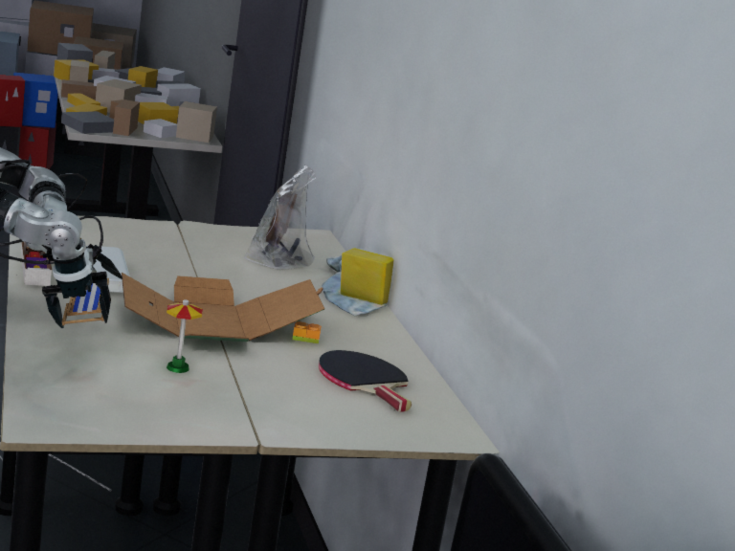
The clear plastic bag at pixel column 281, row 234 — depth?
2.90 m.
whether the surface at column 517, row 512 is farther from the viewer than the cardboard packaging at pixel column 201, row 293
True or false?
False.
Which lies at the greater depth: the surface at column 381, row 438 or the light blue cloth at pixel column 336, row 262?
The light blue cloth at pixel column 336, row 262.
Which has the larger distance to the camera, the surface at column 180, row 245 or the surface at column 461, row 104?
The surface at column 180, row 245.
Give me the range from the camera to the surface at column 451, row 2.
2.56 m.
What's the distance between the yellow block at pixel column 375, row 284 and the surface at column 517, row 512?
1.01 m.
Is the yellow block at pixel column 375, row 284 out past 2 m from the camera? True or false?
True.
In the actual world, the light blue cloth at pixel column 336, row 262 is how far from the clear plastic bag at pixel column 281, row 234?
0.15 m.
